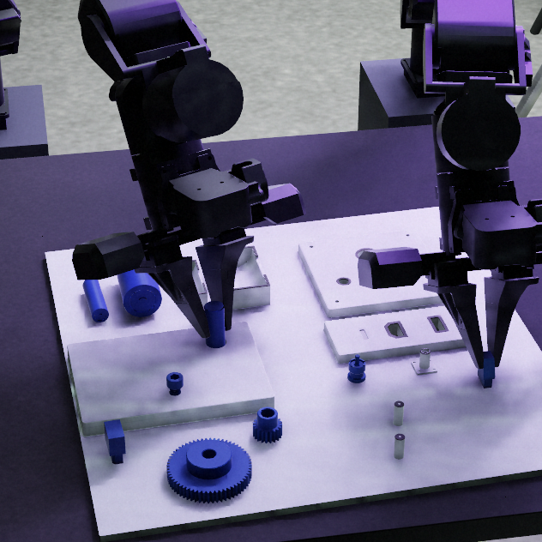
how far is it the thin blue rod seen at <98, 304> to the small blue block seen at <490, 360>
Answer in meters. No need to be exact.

approximately 0.3 m

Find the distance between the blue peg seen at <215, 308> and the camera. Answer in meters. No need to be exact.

approximately 1.2 m

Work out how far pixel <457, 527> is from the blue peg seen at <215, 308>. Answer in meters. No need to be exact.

approximately 0.3 m

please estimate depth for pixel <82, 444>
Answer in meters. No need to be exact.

approximately 1.2 m

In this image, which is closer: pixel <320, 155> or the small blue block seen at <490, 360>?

the small blue block seen at <490, 360>

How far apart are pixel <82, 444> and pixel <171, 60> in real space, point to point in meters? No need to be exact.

approximately 0.3 m

